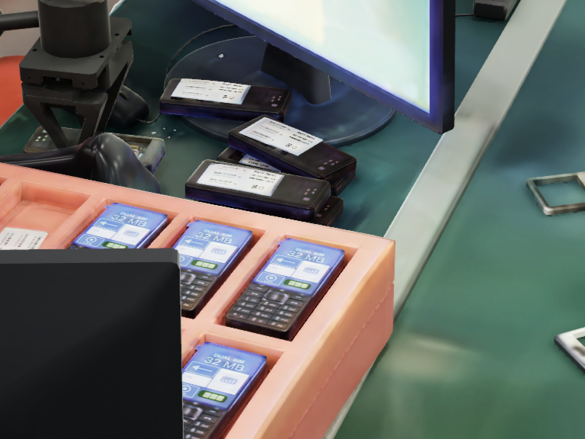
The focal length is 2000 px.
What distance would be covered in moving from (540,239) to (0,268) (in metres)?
0.759

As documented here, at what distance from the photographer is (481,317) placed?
4.968ft

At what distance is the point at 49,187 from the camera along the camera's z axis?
1514 mm

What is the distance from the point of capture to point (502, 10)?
1938 mm

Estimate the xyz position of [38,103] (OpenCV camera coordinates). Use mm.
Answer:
(-205, -94, 1611)

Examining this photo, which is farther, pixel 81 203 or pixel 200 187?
pixel 200 187

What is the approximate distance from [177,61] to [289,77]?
130mm

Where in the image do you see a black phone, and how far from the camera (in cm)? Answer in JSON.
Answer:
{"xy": [282, 187], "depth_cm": 162.0}

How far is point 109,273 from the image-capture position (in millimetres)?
931

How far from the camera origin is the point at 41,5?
62.69 inches

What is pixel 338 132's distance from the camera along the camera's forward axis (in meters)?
1.739

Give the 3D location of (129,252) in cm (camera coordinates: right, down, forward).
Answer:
(-7.7, 1.6, 93.8)

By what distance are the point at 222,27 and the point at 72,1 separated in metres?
0.361

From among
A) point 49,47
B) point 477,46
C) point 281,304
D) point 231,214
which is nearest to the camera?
point 281,304

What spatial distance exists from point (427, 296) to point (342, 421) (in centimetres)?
17.4

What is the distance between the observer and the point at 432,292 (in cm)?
154.4

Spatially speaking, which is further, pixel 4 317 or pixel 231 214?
pixel 231 214

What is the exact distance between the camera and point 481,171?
170.4cm
